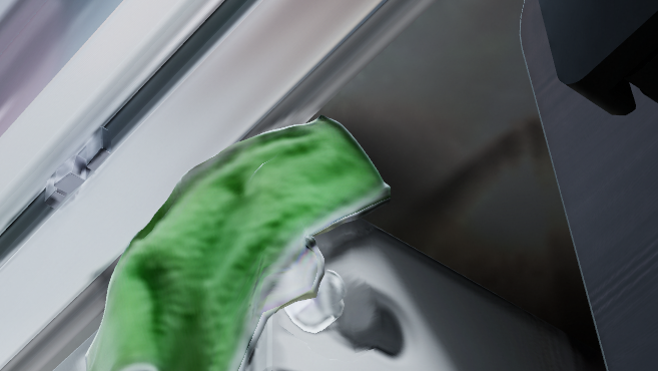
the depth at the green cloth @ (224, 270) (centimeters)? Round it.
65 cm
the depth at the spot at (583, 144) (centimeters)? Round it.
51 cm
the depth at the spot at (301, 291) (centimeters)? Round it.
62 cm
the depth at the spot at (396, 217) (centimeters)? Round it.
77 cm
